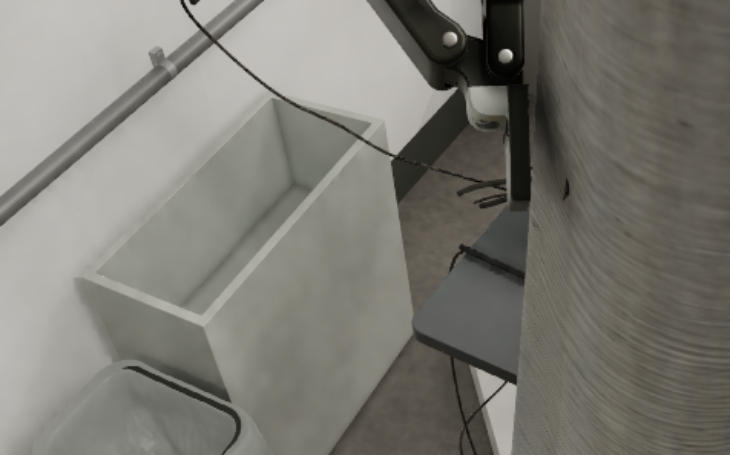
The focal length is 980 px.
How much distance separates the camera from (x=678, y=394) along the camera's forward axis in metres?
0.315

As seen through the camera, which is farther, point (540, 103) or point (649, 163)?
point (540, 103)

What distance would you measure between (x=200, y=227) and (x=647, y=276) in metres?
1.823

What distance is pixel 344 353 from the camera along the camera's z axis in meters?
2.168

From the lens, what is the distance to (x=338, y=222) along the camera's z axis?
6.511 ft

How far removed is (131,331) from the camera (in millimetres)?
1853

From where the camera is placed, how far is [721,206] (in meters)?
0.256

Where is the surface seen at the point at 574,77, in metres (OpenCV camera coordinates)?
(0.059, -0.042, 0.276)

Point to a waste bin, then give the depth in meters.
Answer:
[114,452], 1.818 meters

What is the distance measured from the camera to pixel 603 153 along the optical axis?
27.3 cm

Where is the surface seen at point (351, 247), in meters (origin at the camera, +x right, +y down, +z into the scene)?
(-0.028, 0.042, 2.064)

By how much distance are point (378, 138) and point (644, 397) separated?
5.666ft

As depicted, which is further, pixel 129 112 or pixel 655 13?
pixel 129 112

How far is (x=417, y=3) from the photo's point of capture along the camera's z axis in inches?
12.48

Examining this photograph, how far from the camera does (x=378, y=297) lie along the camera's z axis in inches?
88.22

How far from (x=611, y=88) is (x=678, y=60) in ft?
0.084

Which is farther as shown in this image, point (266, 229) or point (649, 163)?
point (266, 229)

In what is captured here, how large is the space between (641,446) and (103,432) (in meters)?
1.609
